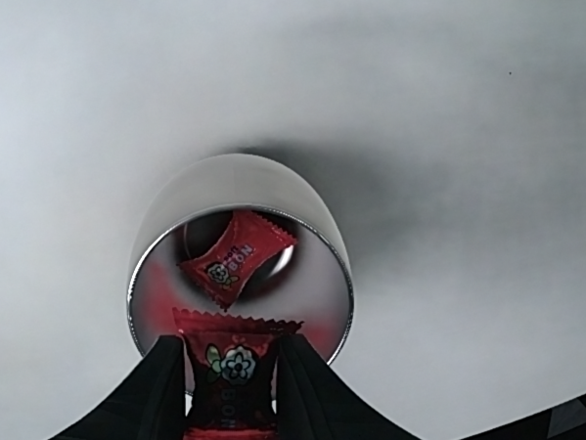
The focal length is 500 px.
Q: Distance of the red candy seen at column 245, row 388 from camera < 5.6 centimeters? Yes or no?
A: no
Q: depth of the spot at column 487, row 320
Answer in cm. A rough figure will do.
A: It's 24 centimeters away.
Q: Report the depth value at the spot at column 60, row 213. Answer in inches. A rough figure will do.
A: It's 8 inches away.
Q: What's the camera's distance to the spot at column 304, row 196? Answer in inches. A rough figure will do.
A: It's roughly 6 inches from the lens.
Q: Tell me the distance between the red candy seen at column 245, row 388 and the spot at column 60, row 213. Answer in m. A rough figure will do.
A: 0.13 meters or so.
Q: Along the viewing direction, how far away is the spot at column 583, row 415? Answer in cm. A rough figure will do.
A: The spot at column 583, row 415 sits about 132 centimeters away.
